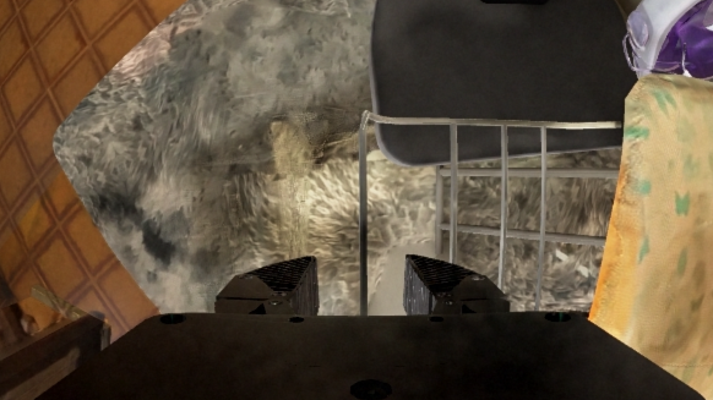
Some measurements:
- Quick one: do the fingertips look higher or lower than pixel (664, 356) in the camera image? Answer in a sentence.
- The fingertips are higher in the camera image.
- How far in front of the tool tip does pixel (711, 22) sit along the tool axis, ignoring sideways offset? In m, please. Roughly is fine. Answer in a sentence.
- The forward offset of pixel (711, 22) from the gripper's fingertips along the gripper's axis is 0.01m.
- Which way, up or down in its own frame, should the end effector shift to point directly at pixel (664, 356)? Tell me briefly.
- Move down.
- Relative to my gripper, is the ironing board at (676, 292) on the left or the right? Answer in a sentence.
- To reach the ironing board at (676, 292), the hand has to go right.
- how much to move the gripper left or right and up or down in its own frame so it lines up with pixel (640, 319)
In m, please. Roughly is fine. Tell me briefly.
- Move the gripper 0.18m right and 0.04m down.
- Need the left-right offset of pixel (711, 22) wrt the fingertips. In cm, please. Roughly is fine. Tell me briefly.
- Measured left/right from the fingertips, pixel (711, 22) sits 26cm right.
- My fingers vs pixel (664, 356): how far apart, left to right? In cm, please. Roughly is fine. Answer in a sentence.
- The left/right displacement of pixel (664, 356) relative to the tool tip is 21cm right.
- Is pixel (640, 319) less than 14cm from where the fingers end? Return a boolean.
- false
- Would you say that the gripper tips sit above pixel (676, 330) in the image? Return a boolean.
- True.
